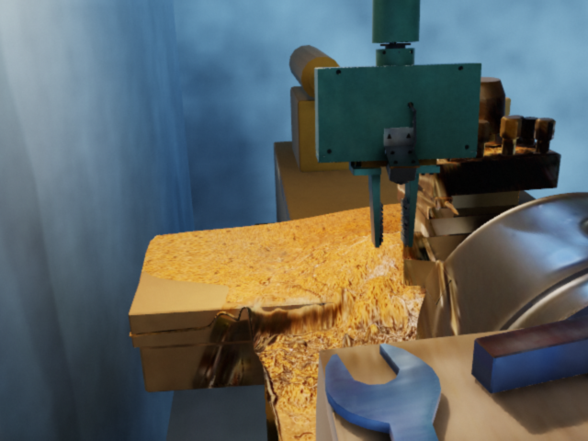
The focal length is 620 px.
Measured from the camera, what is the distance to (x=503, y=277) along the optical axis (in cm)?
43.0

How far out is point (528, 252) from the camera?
0.432 meters

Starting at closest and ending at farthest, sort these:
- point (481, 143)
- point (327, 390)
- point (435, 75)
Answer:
point (327, 390)
point (435, 75)
point (481, 143)

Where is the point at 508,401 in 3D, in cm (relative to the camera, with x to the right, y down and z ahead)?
(7.9, 6.6, 22.9)

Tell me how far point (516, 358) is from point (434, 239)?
1.943 ft

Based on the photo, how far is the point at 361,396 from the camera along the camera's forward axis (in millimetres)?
225

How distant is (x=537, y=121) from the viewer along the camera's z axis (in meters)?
0.762

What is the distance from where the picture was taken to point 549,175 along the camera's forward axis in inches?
30.47

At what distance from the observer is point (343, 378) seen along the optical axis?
0.235m

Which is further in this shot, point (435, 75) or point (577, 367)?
point (435, 75)

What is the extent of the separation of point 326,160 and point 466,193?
0.255m

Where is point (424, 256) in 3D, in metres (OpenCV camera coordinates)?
(0.173, 0.048, 0.822)

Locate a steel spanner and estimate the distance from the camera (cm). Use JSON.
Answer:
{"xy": [412, 397], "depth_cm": 22.4}

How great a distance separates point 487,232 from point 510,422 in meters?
0.272

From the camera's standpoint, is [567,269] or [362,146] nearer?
[567,269]

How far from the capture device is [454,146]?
0.589 meters

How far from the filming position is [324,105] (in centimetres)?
57.4

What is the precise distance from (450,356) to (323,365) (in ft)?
0.171
